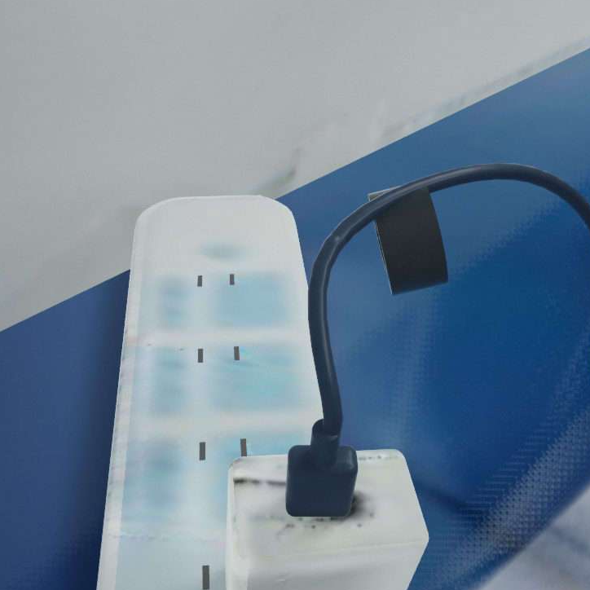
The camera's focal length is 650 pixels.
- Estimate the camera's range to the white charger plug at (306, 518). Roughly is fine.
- 14 cm.
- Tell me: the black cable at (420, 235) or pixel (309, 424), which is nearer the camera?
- The black cable at (420, 235).
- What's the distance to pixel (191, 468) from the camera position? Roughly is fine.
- 21 cm.
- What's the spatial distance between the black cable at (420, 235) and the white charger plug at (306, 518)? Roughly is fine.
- 6 cm.
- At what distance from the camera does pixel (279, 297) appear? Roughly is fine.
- 27 cm.
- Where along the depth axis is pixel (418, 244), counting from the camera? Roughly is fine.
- 13 cm.
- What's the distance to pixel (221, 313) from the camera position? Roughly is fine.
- 26 cm.
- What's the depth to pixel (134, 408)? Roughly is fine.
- 23 cm.
